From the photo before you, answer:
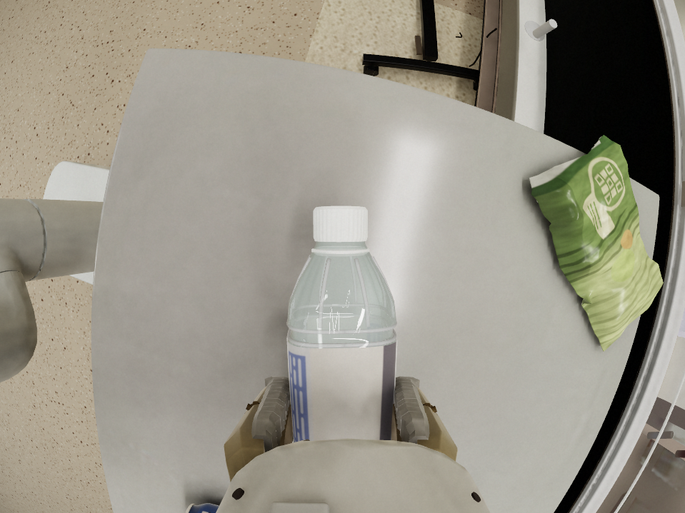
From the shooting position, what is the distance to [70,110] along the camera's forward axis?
1024 millimetres

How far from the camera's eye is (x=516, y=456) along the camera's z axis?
0.966 ft

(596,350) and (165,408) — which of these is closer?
(165,408)

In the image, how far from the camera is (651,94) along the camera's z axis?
1.163ft

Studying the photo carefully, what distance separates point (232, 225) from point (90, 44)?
1.586 meters

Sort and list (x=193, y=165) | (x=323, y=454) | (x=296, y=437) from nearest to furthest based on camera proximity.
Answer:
(x=323, y=454) < (x=296, y=437) < (x=193, y=165)

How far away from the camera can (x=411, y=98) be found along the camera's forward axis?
256 millimetres

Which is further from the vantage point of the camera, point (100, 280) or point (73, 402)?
point (73, 402)

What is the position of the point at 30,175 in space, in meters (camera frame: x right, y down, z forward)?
(-1.423, -0.357, 1.033)

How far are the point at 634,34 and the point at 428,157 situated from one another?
1.990ft

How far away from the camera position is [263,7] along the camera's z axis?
3.426 feet

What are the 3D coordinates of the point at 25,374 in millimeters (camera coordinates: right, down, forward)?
(-1626, 615, 1104)

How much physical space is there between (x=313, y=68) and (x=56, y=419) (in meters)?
1.956

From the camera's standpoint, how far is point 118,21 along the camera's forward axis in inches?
39.35

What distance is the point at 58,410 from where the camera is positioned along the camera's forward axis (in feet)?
3.708

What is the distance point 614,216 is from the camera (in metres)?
0.238

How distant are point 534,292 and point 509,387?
96 millimetres

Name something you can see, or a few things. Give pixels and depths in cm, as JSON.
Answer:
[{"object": "green chip bag", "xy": [601, 219], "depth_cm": 23.8}]
